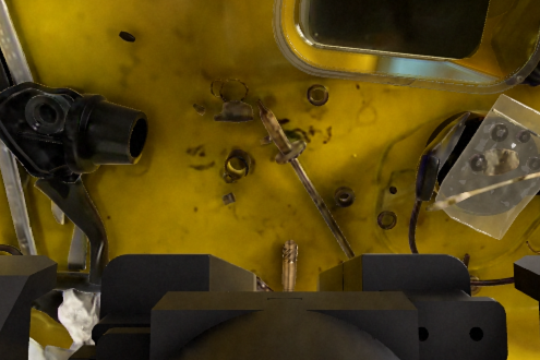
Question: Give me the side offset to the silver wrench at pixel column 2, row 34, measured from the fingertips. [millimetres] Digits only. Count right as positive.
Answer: -136

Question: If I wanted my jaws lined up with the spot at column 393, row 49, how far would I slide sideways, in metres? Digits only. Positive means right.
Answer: 0.051

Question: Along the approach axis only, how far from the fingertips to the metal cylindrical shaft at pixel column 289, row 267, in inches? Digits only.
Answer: 1.9

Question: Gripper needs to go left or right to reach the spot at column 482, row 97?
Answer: right

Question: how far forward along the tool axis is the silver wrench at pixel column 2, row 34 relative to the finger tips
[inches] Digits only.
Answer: 0.3

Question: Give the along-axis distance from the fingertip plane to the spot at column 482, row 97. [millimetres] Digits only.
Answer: 29

